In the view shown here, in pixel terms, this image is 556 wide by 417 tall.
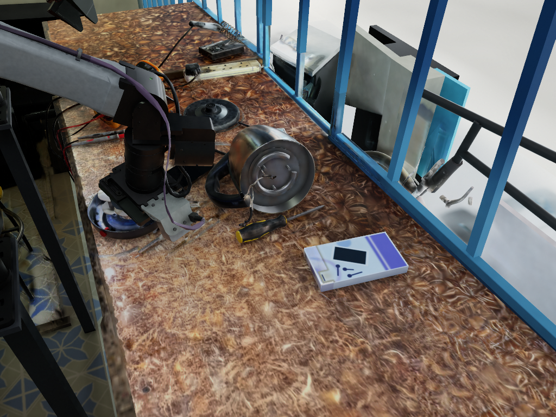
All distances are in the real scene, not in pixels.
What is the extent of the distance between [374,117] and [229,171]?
1722 millimetres

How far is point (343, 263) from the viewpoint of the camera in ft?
2.594

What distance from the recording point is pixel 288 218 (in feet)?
2.894

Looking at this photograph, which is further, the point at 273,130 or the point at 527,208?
the point at 527,208

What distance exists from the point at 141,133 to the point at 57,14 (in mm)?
685

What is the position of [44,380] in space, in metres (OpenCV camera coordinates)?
(-0.487, 0.359, 0.934)

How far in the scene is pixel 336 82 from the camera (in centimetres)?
101.5

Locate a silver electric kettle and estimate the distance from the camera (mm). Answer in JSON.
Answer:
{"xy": [274, 174], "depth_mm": 870}

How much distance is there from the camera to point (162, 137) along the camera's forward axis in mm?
639

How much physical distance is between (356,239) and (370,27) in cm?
177.0

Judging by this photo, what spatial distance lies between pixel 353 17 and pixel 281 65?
996mm

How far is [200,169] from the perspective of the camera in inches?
39.29

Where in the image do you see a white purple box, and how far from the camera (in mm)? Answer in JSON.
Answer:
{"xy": [375, 251], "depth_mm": 815}

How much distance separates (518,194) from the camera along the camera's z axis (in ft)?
4.141

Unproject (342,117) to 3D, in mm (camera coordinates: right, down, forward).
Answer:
(153, -216, 1061)

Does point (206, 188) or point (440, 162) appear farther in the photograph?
point (440, 162)

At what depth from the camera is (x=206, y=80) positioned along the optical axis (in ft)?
4.340

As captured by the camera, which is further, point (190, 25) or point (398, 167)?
point (190, 25)

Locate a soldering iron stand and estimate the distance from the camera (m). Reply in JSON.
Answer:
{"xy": [233, 45], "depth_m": 1.425}

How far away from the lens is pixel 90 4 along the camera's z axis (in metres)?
1.022

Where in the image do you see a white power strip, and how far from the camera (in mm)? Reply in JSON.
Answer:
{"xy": [224, 71], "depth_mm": 1328}
